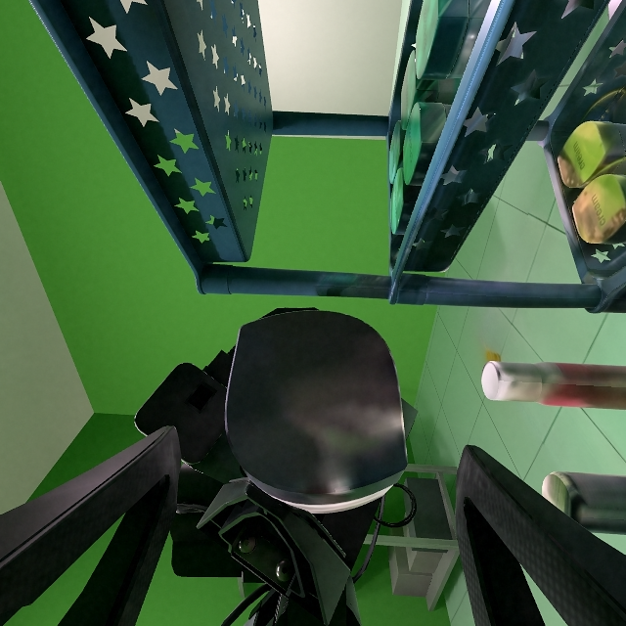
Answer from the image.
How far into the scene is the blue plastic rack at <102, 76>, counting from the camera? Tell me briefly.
5.7 in, roughly.
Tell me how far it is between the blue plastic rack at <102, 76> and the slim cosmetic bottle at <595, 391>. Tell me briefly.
Roughly 12.5 in in a straight line.
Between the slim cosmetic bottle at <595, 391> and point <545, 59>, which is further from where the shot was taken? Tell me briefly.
It's the slim cosmetic bottle at <595, 391>.
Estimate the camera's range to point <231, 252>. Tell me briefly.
It's about 9.9 in away.
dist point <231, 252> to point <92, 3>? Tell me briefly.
Close to 5.8 in.
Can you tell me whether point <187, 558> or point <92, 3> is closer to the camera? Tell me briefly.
Point <92, 3> is the nearer one.
